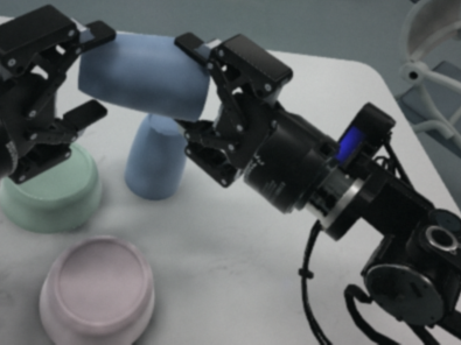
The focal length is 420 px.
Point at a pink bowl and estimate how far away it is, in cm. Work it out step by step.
Position in the image: (85, 283)
Edge pixels: (42, 290), (153, 290)
Size in the image = 153 - 42 = 111 px
Real size ~ 10.6 cm
Distance from the camera = focal length * real size / size in the image = 420 * 10.6 / 111 = 40.1 cm
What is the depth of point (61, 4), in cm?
203.7
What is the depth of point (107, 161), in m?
0.562
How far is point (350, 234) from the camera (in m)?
0.582
